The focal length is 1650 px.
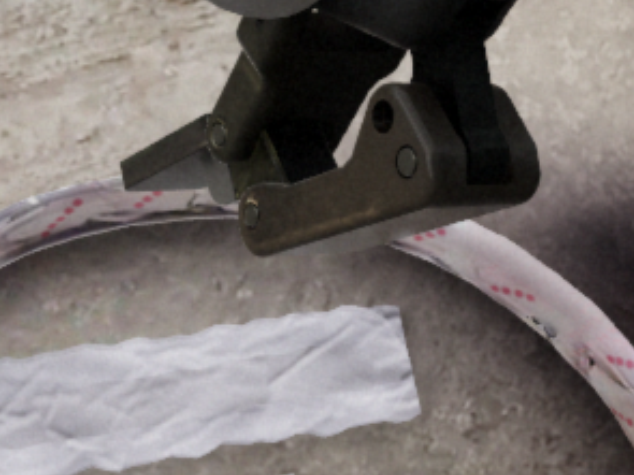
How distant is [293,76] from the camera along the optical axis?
0.317 metres

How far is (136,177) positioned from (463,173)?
0.328 ft

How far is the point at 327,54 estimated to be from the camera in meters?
0.318

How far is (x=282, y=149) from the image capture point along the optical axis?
0.327 metres

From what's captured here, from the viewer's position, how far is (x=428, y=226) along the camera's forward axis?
0.311 m

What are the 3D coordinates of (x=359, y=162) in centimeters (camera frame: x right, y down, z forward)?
(0.8, -1.3, 29.4)

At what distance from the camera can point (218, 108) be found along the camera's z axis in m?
0.330

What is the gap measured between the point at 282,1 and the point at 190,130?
137 mm

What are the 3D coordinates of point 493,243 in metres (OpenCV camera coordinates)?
(0.077, 0.003, 0.719)

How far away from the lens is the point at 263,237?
31.9 centimetres

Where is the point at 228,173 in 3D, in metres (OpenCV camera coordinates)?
(-0.018, -0.013, 0.337)

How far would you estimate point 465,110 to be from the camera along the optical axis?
0.288 m

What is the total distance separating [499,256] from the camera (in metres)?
0.720

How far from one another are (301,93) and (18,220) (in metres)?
0.398

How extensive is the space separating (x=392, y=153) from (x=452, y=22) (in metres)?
0.025

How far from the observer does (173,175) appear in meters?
0.358
